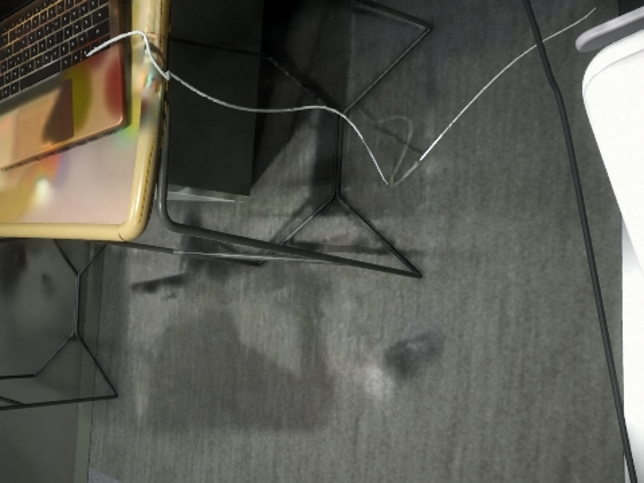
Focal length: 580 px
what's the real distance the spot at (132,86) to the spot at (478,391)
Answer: 885 millimeters
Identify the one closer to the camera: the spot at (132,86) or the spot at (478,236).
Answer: the spot at (132,86)
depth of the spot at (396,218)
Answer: 1297 millimeters
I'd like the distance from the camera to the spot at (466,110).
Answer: 1217 millimeters
